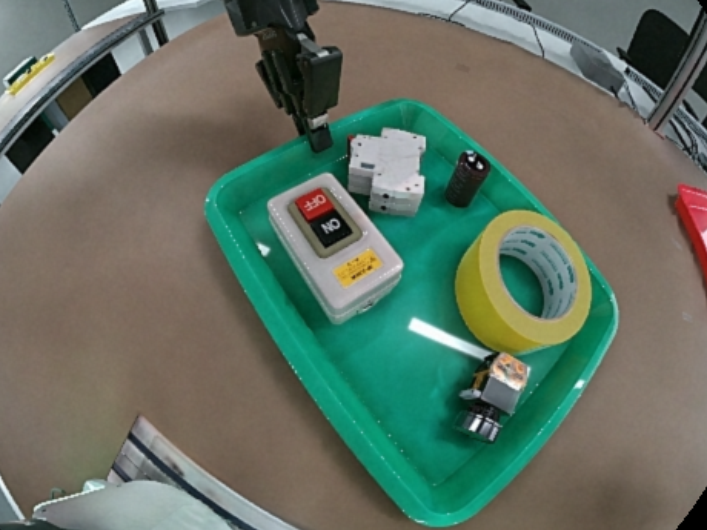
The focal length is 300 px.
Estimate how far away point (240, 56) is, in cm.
47.0
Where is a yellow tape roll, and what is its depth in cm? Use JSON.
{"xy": [531, 237], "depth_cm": 21.9}
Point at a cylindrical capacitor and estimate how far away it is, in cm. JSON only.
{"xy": [474, 168], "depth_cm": 23.5}
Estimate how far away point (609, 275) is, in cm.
24.4
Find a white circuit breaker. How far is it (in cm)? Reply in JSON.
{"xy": [398, 149], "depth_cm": 26.2}
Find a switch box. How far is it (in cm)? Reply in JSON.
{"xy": [360, 265], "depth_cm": 19.4}
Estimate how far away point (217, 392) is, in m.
0.206
